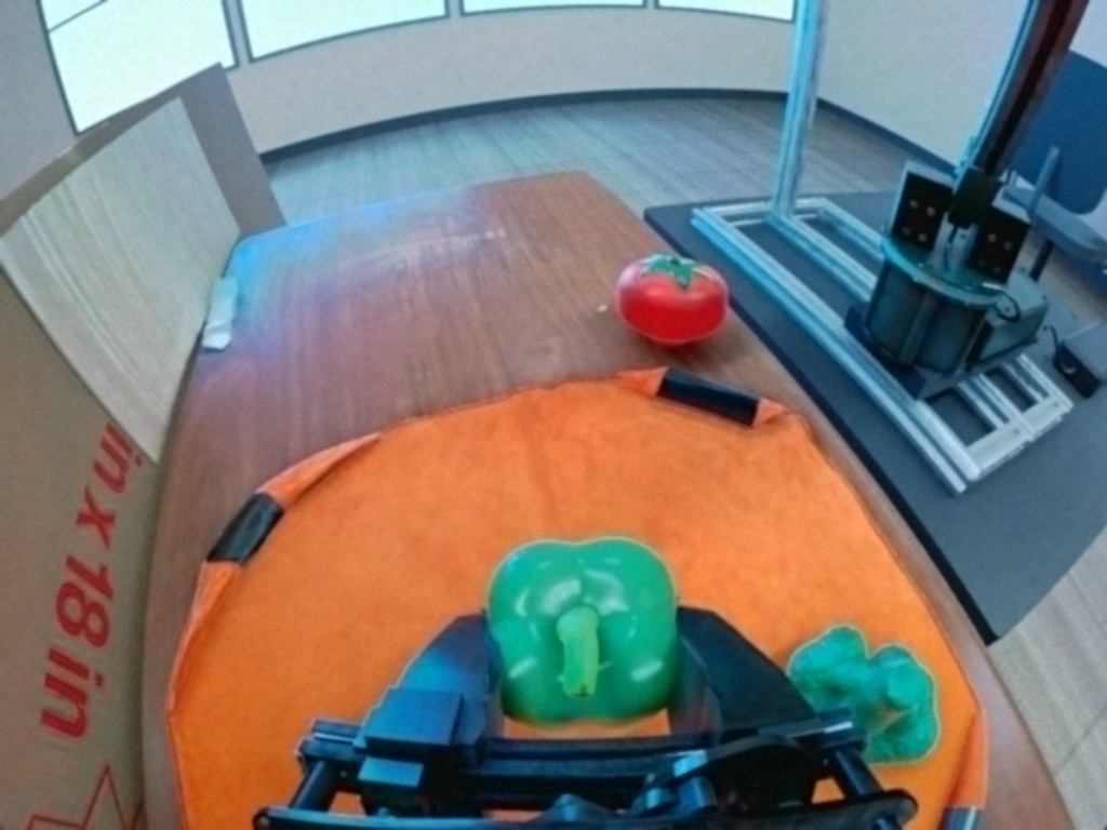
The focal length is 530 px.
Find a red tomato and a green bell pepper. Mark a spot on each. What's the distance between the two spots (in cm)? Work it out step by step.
Red tomato: at (680, 312), depth ≈ 24.6 cm
Green bell pepper: at (547, 612), depth ≈ 10.4 cm
Offset across the image ≈ 10.9 cm
Depth offset = 24.6 - 10.4 = 14.2 cm
Straight-line distance = √(offset across the image² + depth offset²) = √(10.9² + 14.2²) = 17.9 cm
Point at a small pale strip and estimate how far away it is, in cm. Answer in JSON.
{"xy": [226, 290], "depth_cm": 35.0}
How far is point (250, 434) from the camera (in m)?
0.250
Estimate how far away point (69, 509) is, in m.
0.155
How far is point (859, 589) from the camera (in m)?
0.179
